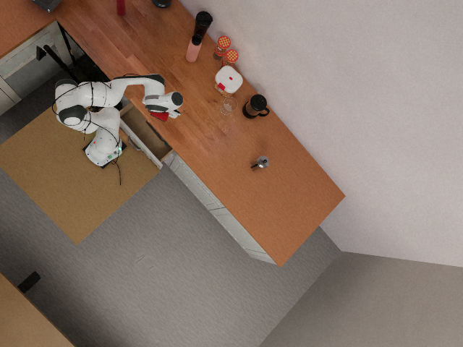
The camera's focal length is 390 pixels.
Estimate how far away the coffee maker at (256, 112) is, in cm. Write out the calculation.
Actual span ≈ 15.1 cm
Edges: (242, 107), (265, 116)
Span in pixels = √((265 − 242)² + (116 − 107)²) = 25 px
Distance from the camera = focal length × actual span ÷ span in pixels = 390 × 15.1 ÷ 25 = 235.6 cm
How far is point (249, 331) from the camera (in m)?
3.030
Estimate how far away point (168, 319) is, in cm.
289.9
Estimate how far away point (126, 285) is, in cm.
285.7
